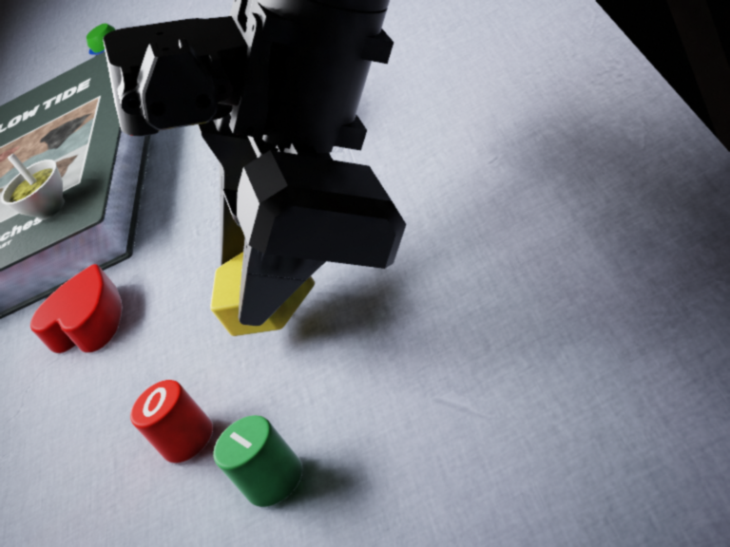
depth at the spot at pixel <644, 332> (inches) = 18.4
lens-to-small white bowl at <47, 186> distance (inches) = 27.9
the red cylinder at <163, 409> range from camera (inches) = 20.9
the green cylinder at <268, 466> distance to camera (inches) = 19.0
